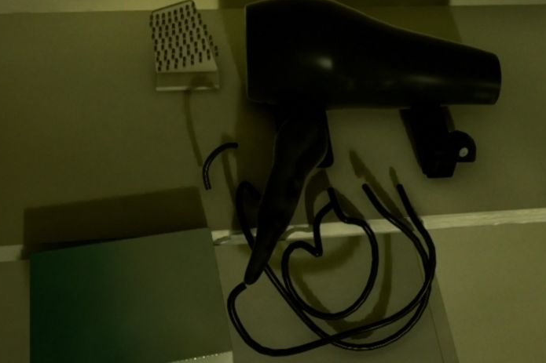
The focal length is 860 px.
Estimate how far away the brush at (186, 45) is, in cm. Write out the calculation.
Physical size ≈ 5.2 cm
Opposite edges: (154, 49), (212, 43)
Size in pixels = √((212 − 154)² + (49 − 43)²) = 58 px
Depth = focal length × physical size ÷ size in pixels = 860 × 5.2 ÷ 58 = 77.1 cm
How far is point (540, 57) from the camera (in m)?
0.861
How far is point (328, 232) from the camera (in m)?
0.696
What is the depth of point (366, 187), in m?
0.699
